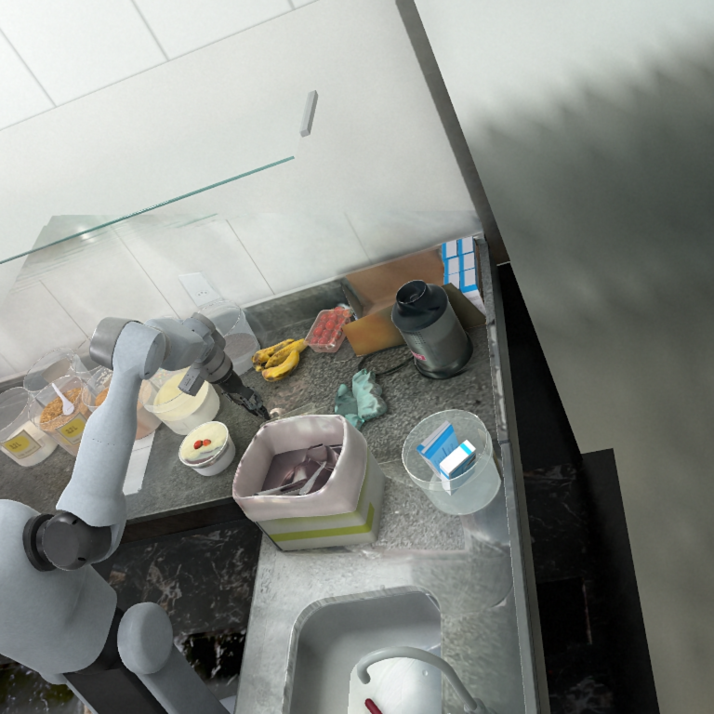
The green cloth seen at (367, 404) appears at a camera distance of 6 feet.
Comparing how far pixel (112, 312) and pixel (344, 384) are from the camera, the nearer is pixel (344, 384).
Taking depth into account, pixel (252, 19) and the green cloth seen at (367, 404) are 3 feet apart.
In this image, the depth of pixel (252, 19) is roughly 6 feet.
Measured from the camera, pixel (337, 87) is 6 feet away.
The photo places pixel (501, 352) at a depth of 6 feet.
